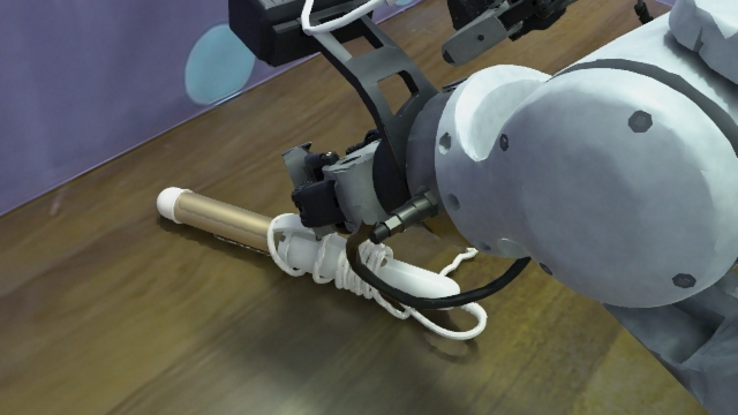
Q: Does the camera see point (x=145, y=395) from a shorter distance than point (x=40, y=203)? Yes or no?
A: Yes
Q: Point (x=239, y=338) is how far from the camera? A rough figure will do. Spell it out.
A: Thirty-nine centimetres
Q: whats closer to the camera point (x=575, y=136) or point (x=70, y=410)
A: Point (x=575, y=136)
Q: In this image, is point (x=148, y=395) over 18 centimetres away from the camera? Yes or no?
A: Yes
Q: i need the depth for point (x=257, y=129)
A rough figure will do. Spell it out.
A: Fifty-five centimetres
Q: What's the as-the-crow-flies distance from point (x=239, y=338) to point (x=257, y=129)? A rough figure will do. Spell it out.
A: Twenty-three centimetres
